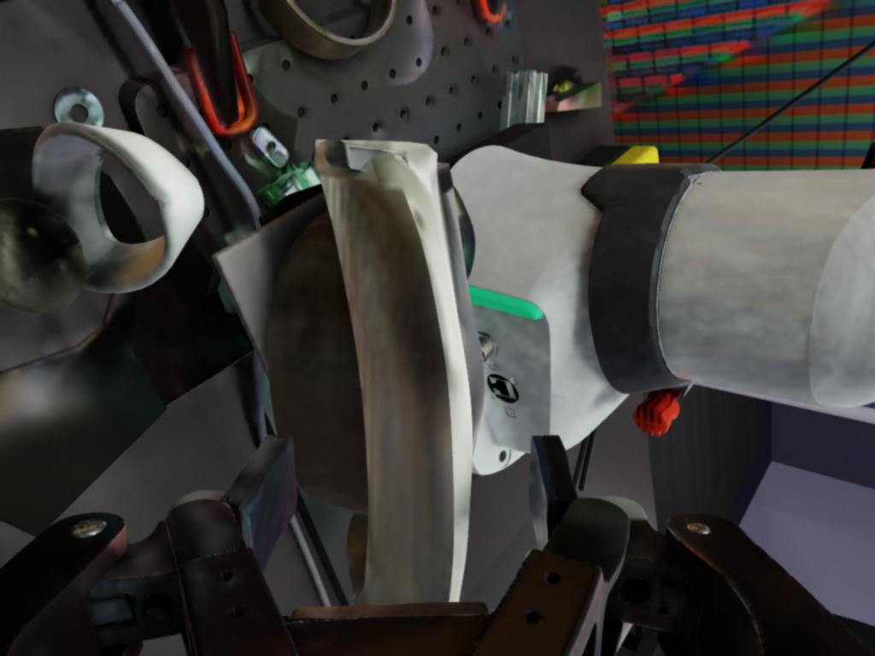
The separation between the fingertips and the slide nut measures 9.2 inches.
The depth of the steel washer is 11.6 inches.
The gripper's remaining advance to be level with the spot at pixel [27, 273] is 1.4 inches.
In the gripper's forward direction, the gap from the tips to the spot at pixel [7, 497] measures 4.2 inches.
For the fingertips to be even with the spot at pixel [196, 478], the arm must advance 7.0 inches.
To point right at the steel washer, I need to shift 6.1 inches left and 4.1 inches up.
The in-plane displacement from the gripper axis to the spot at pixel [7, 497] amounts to 7.3 inches left and 2.7 inches down.
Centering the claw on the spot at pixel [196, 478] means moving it 5.1 inches left and 3.8 inches down.
